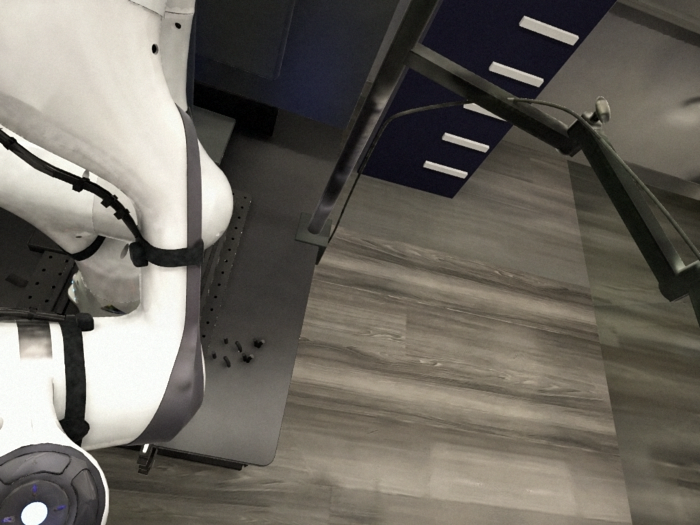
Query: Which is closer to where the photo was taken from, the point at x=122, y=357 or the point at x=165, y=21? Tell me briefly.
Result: Looks like the point at x=122, y=357.
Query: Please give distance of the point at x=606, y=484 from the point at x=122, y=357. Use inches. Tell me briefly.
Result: Around 77.8 inches, point to point.
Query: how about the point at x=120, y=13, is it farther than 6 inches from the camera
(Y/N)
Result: Y
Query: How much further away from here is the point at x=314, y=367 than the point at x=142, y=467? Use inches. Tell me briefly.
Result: Looks like 35.3 inches.
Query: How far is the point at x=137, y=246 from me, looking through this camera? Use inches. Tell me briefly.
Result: 13.5 inches.
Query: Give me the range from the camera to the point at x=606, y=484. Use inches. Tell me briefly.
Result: That's 71.4 inches.
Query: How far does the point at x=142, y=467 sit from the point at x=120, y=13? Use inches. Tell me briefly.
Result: The distance is about 28.9 inches.
